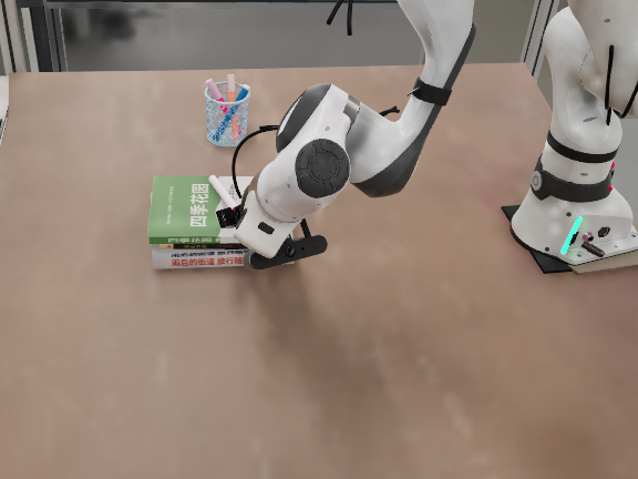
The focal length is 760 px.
> how far away is the point at (x=300, y=423) from the camera in this shot
(A) 1.0 m
(B) 2.1 m
A
> Measure the straight-line distance from the mesh pen cup at pixel (x=226, y=142) to the book at pixel (x=181, y=253).
(A) 0.8 m
(B) 0.4 m
B
> What is the true 3D distance from the point at (x=300, y=423) to the point at (x=209, y=71)?
(A) 1.8 m
(B) 5.6 m
(C) 3.2 m
(D) 1.0 m
D
> If I'm looking through this camera, how far away is the book at pixel (x=181, y=253)?
(A) 1.2 m
(B) 0.8 m
A
> is the point at (x=432, y=83) more distant from the lens than the mesh pen cup at pixel (x=226, y=142)
(A) Yes
(B) No
B
> Would you say the point at (x=565, y=65) or the point at (x=265, y=109) is farther from the camera?
(A) the point at (x=265, y=109)
(B) the point at (x=565, y=65)
A
> Out of the point at (x=145, y=407) and the point at (x=275, y=285), which one is the farther away?
(A) the point at (x=145, y=407)
(B) the point at (x=275, y=285)
B
> Find the depth of the point at (x=209, y=71).
(A) 1.8 m
(B) 3.5 m
A
